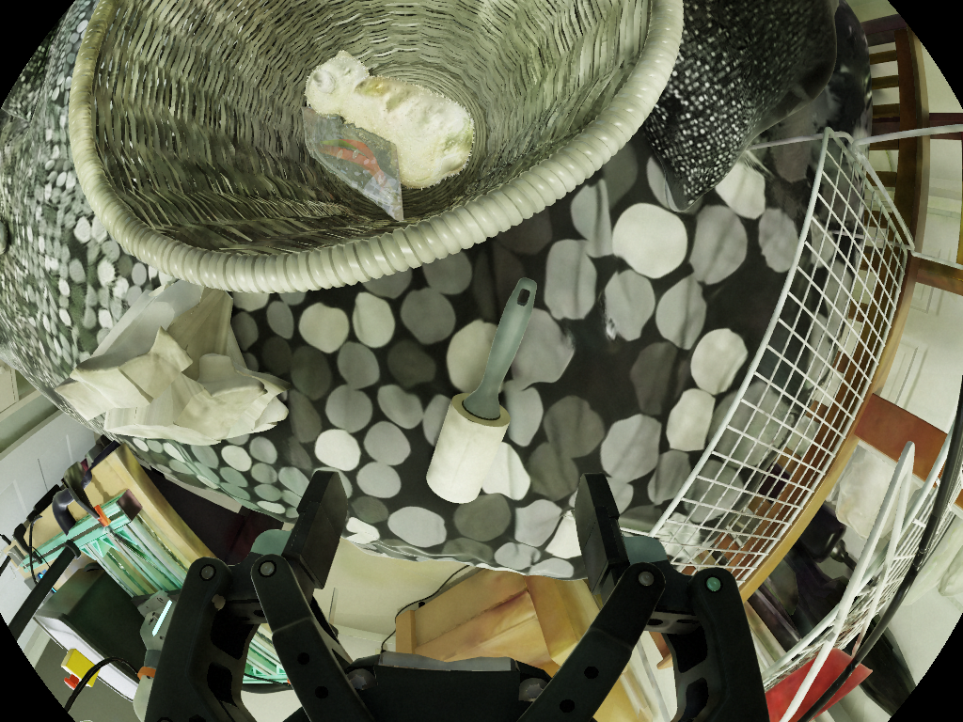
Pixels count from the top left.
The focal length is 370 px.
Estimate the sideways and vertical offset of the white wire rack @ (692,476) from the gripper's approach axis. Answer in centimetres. 20.4 centimetres right / 14.2 centimetres down.
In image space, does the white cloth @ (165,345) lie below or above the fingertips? Above.
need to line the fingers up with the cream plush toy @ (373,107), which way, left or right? Left.
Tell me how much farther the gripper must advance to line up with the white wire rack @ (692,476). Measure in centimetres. 10.9 centimetres.
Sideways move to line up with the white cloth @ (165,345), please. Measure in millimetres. 208 millimetres left.
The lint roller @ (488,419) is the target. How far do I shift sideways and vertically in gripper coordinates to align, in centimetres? 1.4 centimetres right / 12.5 centimetres down.
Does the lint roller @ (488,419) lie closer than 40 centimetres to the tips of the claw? Yes.
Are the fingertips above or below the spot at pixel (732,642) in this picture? Above.
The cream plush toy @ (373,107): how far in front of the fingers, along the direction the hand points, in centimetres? 22.3 centimetres.
